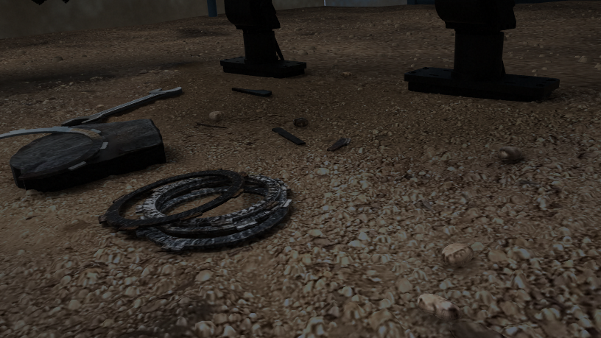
**From the camera, how far is the mottled grey clutch plate located at [152, 236]?
1: 0.349 m
2: 0.159 m**
1

**depth from camera for point [441, 213]
1: 0.073 m
2: 0.348 m
3: 0.033 m
4: 0.159 m**
2

**Please tell me whether point [446, 43] or the silver open end wrench located at [143, 100] is farther from the camera.
1: the silver open end wrench located at [143, 100]
2: point [446, 43]**
2

**Distance of the broken clutch plate located at [103, 146] from the lens?
1: 0.187 m
2: 0.303 m
3: 0.491 m**
3

**Identify the one closer to the camera: point [586, 35] or point [218, 222].
1: point [218, 222]
2: point [586, 35]**
1

**how far away is the mottled grey clutch plate located at [152, 236] from the silver open end wrench located at [143, 100]
1: 0.466 m
2: 0.219 m
3: 0.048 m
4: 0.103 m**
1

**Is it more than 0.6 m from the camera to point [62, 243]?
1: No
2: Yes**
1

